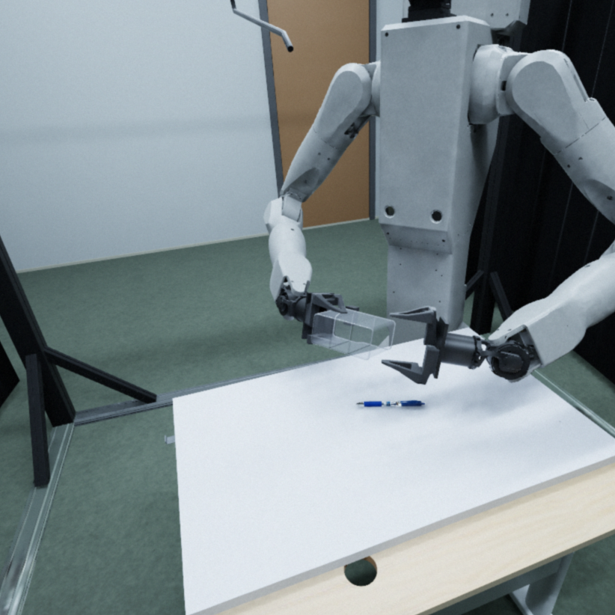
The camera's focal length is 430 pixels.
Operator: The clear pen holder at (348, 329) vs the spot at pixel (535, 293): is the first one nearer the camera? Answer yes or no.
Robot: Yes.
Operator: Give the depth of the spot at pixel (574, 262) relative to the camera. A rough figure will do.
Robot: 2.0m.
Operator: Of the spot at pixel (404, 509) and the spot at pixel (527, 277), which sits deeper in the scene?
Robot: The spot at pixel (527, 277).
